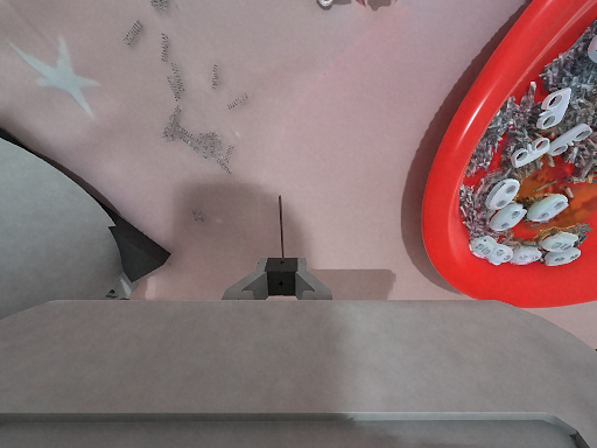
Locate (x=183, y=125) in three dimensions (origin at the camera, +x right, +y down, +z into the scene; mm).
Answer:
(-70, -60, 124)

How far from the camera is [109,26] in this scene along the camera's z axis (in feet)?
0.325

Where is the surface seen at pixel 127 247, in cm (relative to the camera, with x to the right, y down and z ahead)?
(-13.6, 1.9, 16.3)

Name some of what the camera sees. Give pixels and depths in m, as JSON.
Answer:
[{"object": "white shell", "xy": [501, 194], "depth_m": 0.132}, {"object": "cord lock", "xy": [500, 254], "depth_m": 0.170}]

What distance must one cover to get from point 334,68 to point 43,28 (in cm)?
14.4

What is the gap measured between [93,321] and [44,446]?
0.035 metres

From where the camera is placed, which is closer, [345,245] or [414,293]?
[345,245]

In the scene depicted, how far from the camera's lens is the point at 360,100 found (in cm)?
11.5

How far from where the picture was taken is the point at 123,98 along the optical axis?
0.117 meters

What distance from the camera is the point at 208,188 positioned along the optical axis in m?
0.148

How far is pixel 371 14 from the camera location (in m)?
0.095

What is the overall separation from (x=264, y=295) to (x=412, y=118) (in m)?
0.135

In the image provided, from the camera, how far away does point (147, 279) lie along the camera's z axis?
0.209 m

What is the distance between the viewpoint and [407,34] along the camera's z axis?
3.90 inches

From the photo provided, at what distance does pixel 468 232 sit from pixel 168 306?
0.205 metres

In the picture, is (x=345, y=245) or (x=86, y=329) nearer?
(x=86, y=329)

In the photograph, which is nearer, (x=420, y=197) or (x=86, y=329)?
(x=86, y=329)

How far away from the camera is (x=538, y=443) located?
0.149 ft
